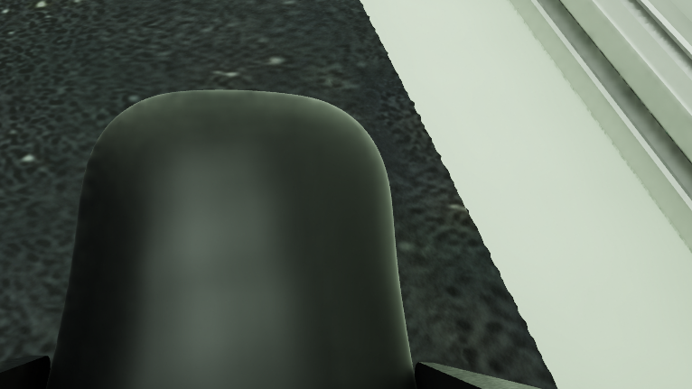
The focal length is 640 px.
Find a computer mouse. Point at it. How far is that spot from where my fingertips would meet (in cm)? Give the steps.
Where the fingertips would meet: pixel (234, 384), depth ≈ 11.3 cm
Computer mouse: pixel (274, 294), depth ≈ 10.0 cm
Ahead = object depth - fingertip depth = 10.0 - 11.3 = -1.3 cm
Right of the fingertips ≈ 0.7 cm
Down from the fingertips ≈ -1.8 cm
Distance = sqrt(ahead^2 + right^2 + down^2) = sqrt((-1.3)^2 + 0.7^2 + (-1.8)^2) = 2.3 cm
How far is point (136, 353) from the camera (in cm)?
9.6
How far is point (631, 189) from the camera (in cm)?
27.8
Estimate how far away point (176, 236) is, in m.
0.105
